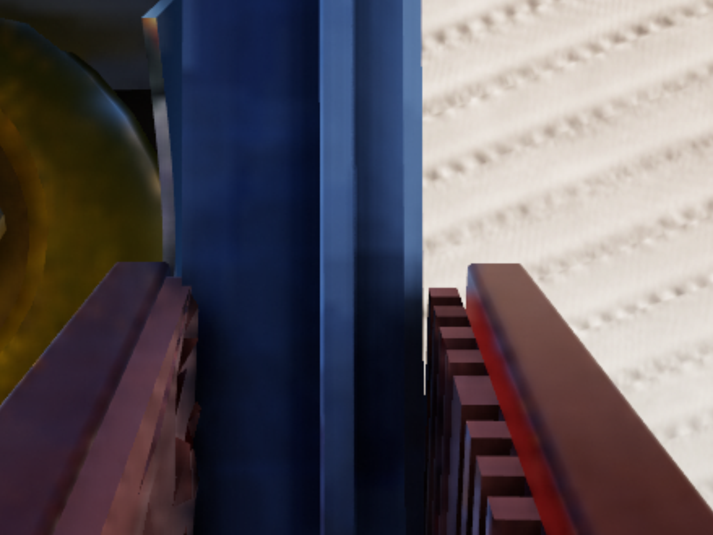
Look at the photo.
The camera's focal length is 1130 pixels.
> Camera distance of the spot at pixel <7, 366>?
roughly 0.114 m
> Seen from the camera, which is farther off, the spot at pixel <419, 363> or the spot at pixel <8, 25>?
the spot at pixel <8, 25>
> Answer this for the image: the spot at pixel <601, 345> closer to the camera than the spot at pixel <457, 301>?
no
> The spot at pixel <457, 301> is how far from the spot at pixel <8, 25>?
roughly 0.076 m
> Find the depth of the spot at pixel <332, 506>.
roughly 0.067 m
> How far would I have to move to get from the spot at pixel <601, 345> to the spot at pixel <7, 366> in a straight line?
roughly 0.120 m
